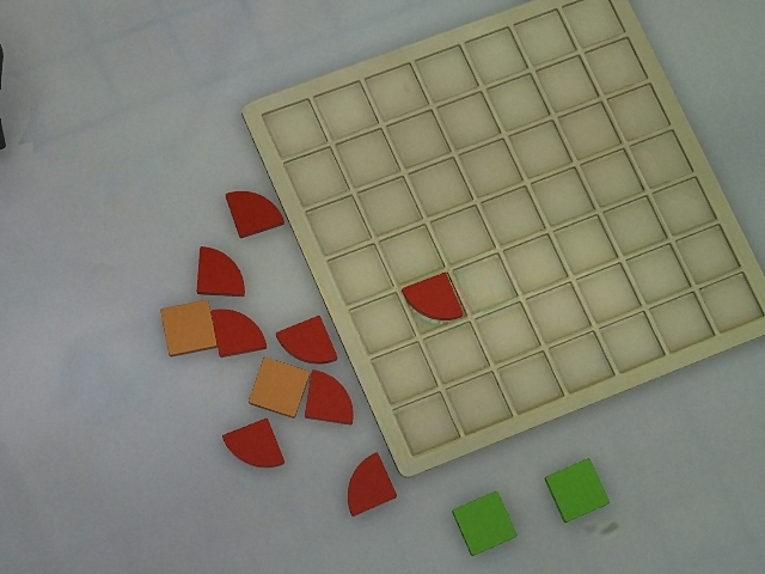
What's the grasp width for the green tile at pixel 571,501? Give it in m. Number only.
0.026
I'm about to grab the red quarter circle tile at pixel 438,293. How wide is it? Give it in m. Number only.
0.023
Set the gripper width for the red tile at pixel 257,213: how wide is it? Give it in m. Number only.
0.022
